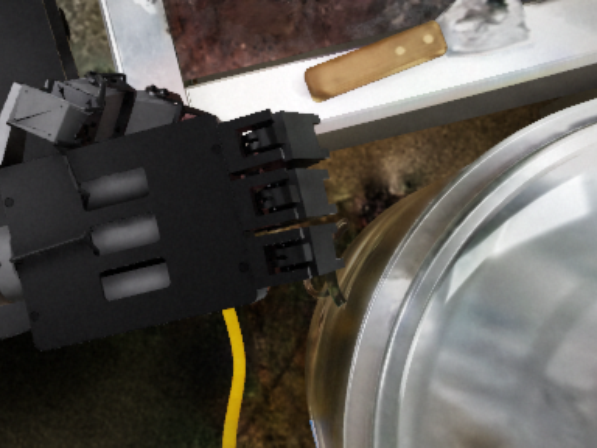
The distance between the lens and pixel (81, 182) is 500 mm.
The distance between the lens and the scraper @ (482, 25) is 718 mm.
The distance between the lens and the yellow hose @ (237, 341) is 1343 mm.
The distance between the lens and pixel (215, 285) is 489 mm.
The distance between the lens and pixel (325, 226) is 533 mm.
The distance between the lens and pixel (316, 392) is 1003 mm.
